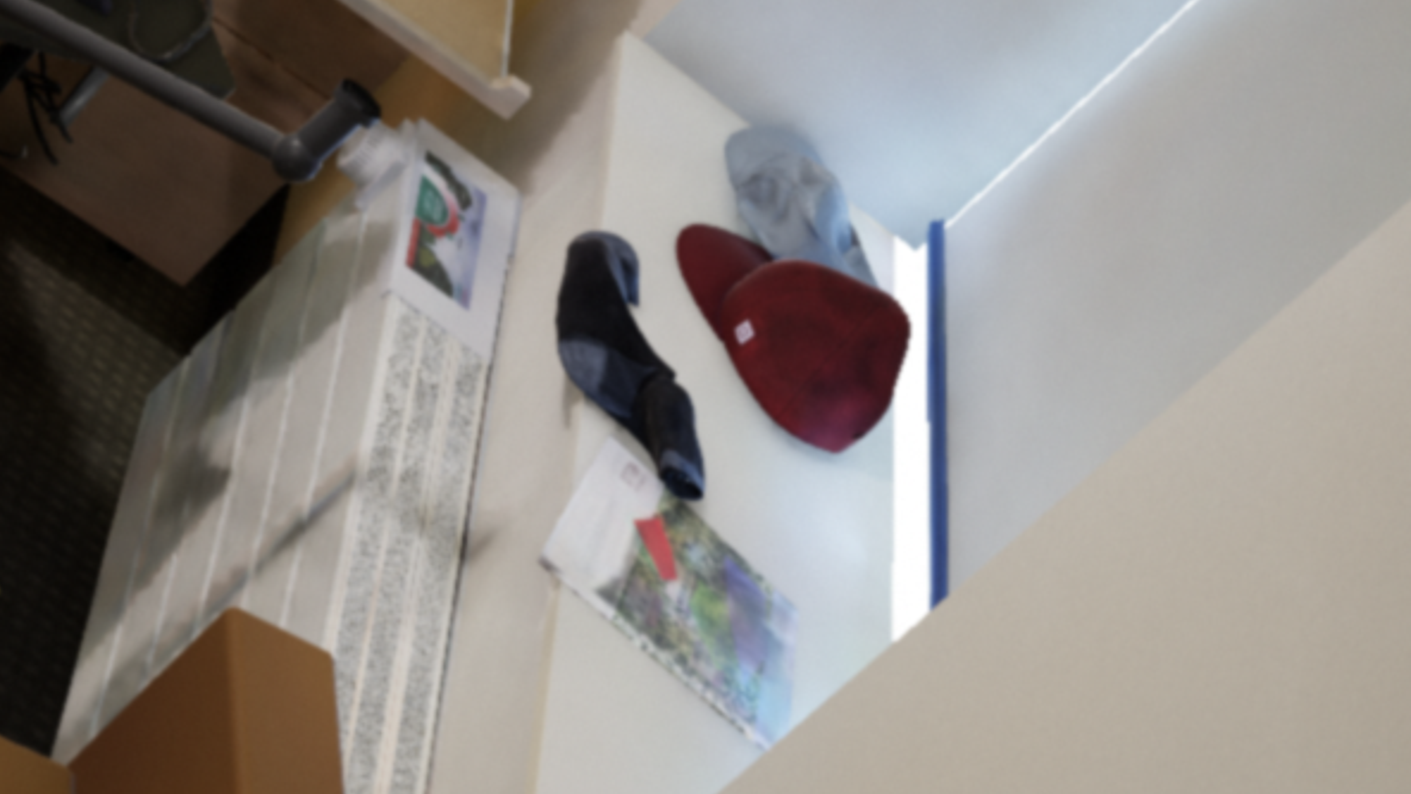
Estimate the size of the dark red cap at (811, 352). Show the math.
Actual span: about 19.4 cm
Edge pixels: (698, 307), (895, 386)
Apparent span = sqrt((895 - 698)^2 + (386 - 307)^2) = 212 px
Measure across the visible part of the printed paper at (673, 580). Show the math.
Actual span: about 24.7 cm
Edge pixels: (572, 495), (793, 680)
Apparent span = sqrt((793 - 572)^2 + (680 - 495)^2) = 288 px
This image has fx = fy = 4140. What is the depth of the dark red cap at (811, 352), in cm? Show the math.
Depth = focal length * actual span / apparent span = 4140 * 19.4 / 212 = 378.8 cm
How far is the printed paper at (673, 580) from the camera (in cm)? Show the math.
Depth = focal length * actual span / apparent span = 4140 * 24.7 / 288 = 355.1 cm
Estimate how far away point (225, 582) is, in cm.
363.6
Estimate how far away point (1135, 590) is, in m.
2.592
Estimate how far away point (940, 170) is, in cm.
414.6
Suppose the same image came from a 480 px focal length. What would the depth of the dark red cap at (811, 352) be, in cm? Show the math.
Depth = focal length * actual span / apparent span = 480 * 19.4 / 212 = 43.9 cm
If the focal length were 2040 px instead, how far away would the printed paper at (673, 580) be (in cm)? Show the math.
Depth = focal length * actual span / apparent span = 2040 * 24.7 / 288 = 175.0 cm
